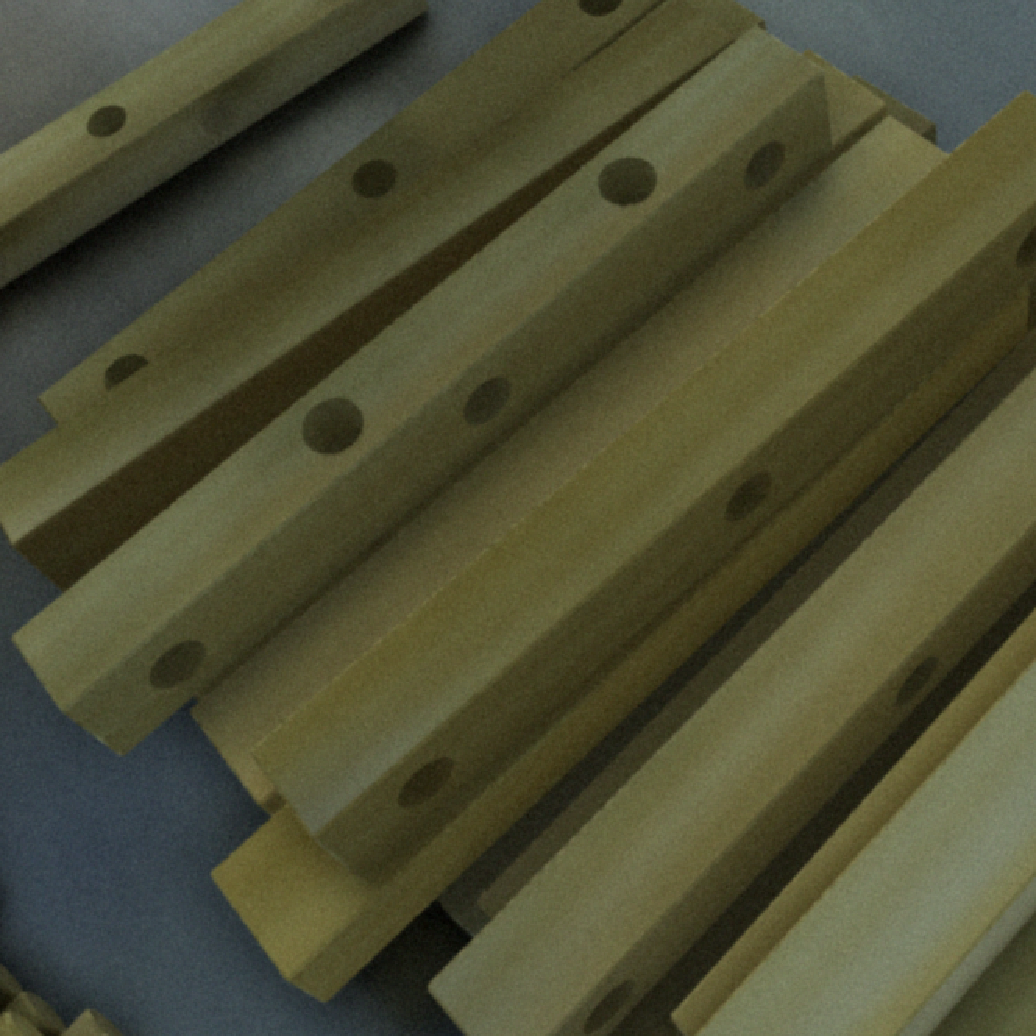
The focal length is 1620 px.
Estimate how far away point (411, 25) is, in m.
0.33
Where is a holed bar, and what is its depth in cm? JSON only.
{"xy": [642, 918], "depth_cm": 19.0}
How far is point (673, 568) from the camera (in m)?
0.21
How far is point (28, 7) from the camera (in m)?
0.36
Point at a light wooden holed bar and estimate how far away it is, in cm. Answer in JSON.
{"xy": [256, 33], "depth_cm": 31.9}
